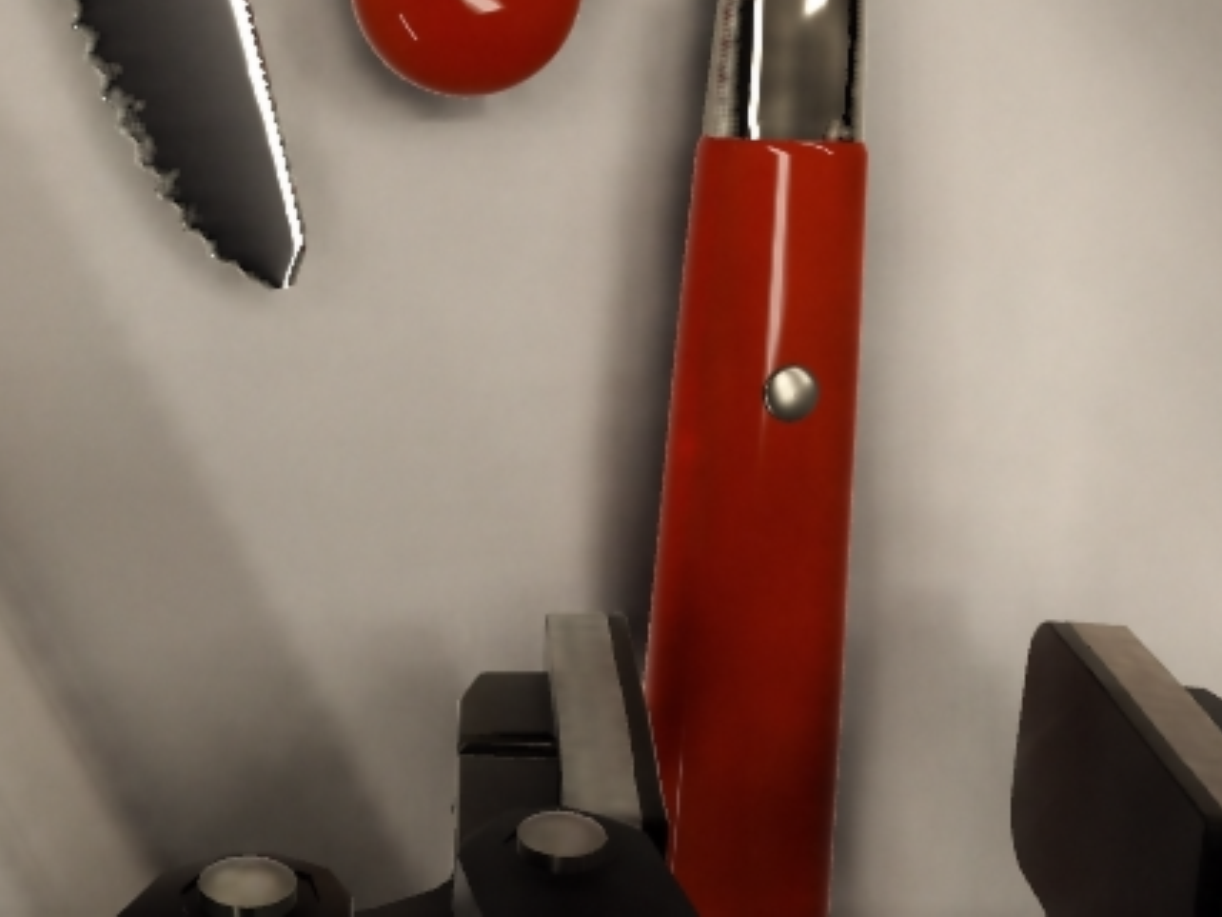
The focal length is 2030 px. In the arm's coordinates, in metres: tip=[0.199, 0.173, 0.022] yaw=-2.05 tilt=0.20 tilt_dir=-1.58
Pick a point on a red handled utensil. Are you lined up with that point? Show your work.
Red handled utensil: pixel (766, 429)
Where the gripper would land: (787, 704)
Gap right in the image ≈ -0.004 m
Gap up in the image ≈ 0.024 m
Image right, in the arm's axes = (cos(yaw), sin(yaw)) = (cos(-2.05), sin(-2.05)) = (-0.461, -0.887)
Image up, in the arm's axes = (-sin(yaw), cos(yaw)) = (0.887, -0.461)
Move = gap right · image right + gap up · image up = -0.004 · (-0.461, -0.887) + 0.024 · (0.887, -0.461) = (0.023, -0.008) m
Goal = tip + move = (0.199, 0.173) + (0.023, -0.008) = (0.222, 0.165) m
Length of the move = √(0.023² + (-0.008)²) = 0.024 m
Lined up (within 0.02 m)? 0.024 ≥ 0.02, so no
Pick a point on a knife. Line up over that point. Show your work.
Knife: pixel (187, 92)
Where the gripper would land: (787, 704)
Gap right in the image ≈ -0.050 m
Gap up in the image ≈ 0.051 m
Image right, in the arm's axes = (cos(yaw), sin(yaw)) = (cos(-2.05), sin(-2.05)) = (-0.461, -0.887)
Image up, in the arm's axes = (-sin(yaw), cos(yaw)) = (0.887, -0.461)
Move = gap right · image right + gap up · image up = -0.050 · (-0.461, -0.887) + 0.051 · (0.887, -0.461) = (0.068, 0.021) m
Goal = tip + move = (0.199, 0.173) + (0.068, 0.021) = (0.267, 0.194) m
Length of the move = √(0.068² + 0.021²) = 0.071 m
Already lined up (within 0.02 m)? 0.071 ≥ 0.02, so no
